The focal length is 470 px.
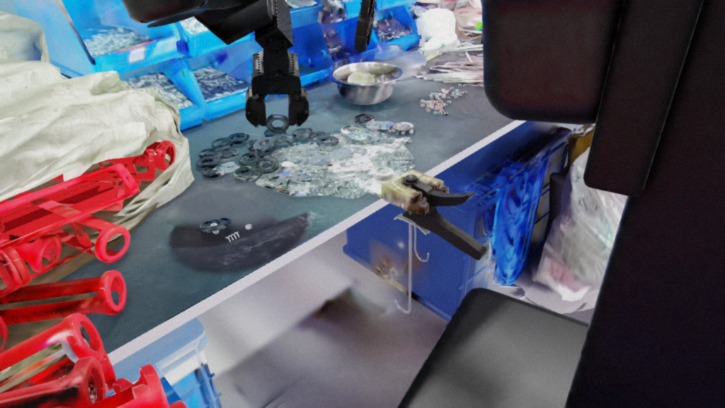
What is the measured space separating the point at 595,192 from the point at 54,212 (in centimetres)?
105.0

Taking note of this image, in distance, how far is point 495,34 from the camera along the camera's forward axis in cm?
41.6

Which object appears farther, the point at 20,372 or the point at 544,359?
the point at 544,359

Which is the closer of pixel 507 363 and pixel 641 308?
pixel 641 308

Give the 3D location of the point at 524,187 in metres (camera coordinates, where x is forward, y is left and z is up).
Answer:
(1.241, -0.428, 0.044)

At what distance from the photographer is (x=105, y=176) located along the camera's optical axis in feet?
2.550

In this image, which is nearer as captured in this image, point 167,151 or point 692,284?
point 692,284

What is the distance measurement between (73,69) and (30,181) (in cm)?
45.7

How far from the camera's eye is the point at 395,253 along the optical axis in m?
1.360

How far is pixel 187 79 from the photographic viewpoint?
1059 mm

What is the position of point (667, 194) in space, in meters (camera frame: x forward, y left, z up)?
(0.414, -0.268, 0.008)

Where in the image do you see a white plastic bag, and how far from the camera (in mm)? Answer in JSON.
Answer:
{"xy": [439, 32], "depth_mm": 1509}

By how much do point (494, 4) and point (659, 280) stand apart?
1.004ft

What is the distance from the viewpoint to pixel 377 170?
83.8 centimetres

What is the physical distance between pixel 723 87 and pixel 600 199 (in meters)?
0.749

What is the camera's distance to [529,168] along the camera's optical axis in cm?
122.5

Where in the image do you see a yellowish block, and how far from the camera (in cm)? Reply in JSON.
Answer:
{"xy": [377, 188], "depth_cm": 81.8}

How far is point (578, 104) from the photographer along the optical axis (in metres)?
0.407

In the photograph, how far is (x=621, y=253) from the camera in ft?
1.526

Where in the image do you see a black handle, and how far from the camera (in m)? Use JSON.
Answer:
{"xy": [474, 248], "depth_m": 0.732}
